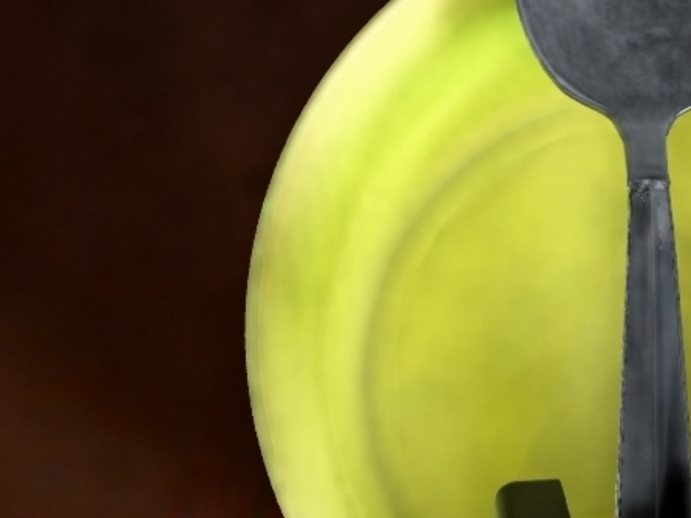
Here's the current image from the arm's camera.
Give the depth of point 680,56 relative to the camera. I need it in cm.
20.0 cm

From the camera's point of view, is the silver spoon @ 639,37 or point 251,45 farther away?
point 251,45

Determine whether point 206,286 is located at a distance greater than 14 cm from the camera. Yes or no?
yes

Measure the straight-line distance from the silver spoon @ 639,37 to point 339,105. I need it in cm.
4.1 cm

